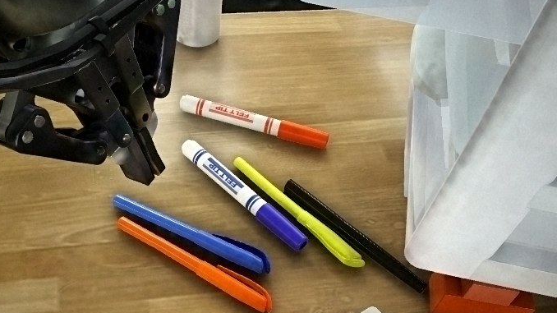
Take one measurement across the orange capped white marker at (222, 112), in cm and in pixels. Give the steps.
Physical size ≈ 9.2 cm
Edges: (180, 101), (278, 128)
Size in the image = √((278 - 180)² + (128 - 101)²) = 102 px
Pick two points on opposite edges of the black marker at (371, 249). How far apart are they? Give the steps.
Physical size ≈ 7.8 cm
Edges: (340, 226), (424, 289)
Size in the image = √((424 - 340)² + (289 - 226)²) = 105 px
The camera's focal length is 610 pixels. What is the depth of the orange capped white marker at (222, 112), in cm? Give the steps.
Distance from the camera = focal length · physical size / size in the image = 610 · 9.2 / 102 = 55.0 cm
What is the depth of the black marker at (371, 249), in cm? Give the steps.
Distance from the camera = focal length · physical size / size in the image = 610 · 7.8 / 105 = 45.3 cm
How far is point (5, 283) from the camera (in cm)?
43.6
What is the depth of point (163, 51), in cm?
34.2
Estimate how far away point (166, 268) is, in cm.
45.4
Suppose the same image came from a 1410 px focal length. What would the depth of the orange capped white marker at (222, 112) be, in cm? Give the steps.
Distance from the camera = focal length · physical size / size in the image = 1410 · 9.2 / 102 = 127.2 cm
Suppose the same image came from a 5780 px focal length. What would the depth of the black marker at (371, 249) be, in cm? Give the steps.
Distance from the camera = focal length · physical size / size in the image = 5780 · 7.8 / 105 = 429.4 cm
